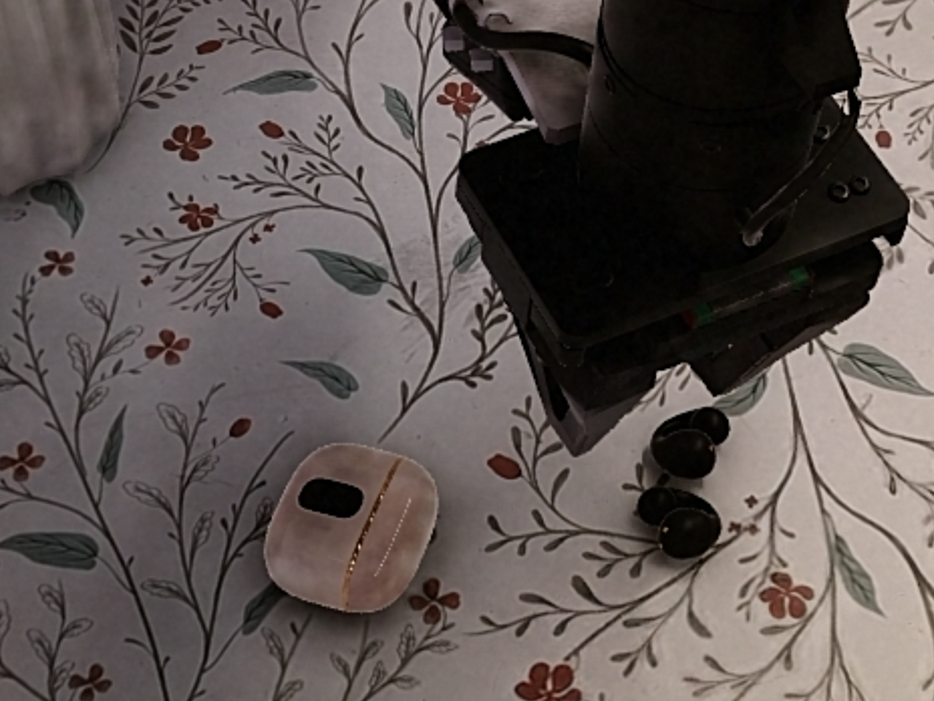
width across the pale pink earbud case at x=337, y=502 (mm) = 45
the pale pink earbud case at x=337, y=502 distance to camera (mm) = 726
viewer distance to the black wireless earbud at x=691, y=446 (mm) = 744
